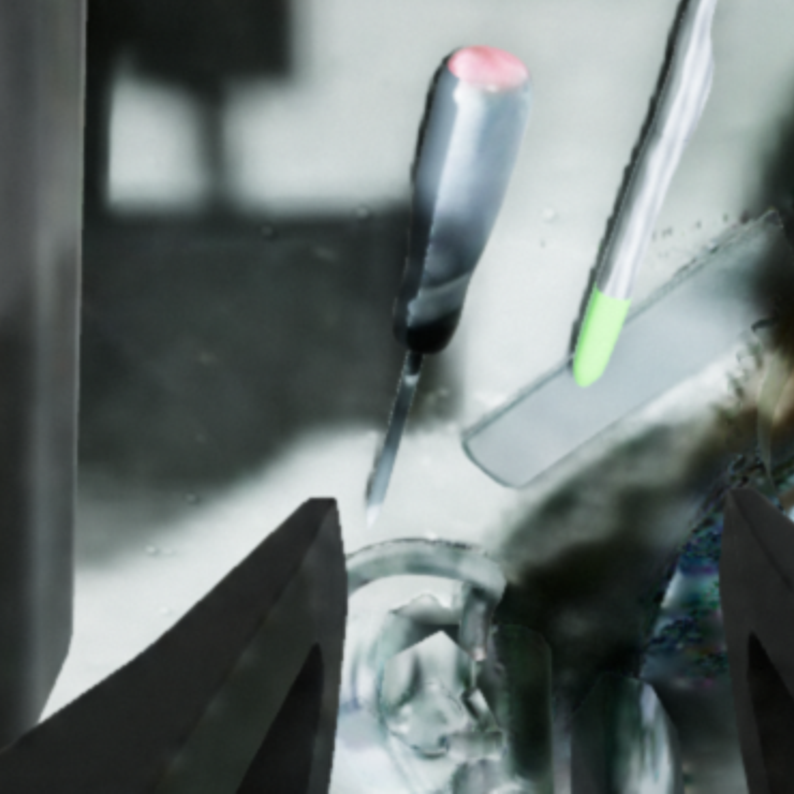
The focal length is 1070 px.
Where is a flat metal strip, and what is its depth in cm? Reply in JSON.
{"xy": [707, 301], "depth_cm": 32.8}
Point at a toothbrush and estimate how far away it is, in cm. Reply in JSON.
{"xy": [681, 86], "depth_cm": 28.1}
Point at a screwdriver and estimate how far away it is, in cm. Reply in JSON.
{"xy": [479, 97], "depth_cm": 26.9}
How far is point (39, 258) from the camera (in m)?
0.208
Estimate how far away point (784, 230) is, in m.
0.316
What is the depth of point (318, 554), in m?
0.101
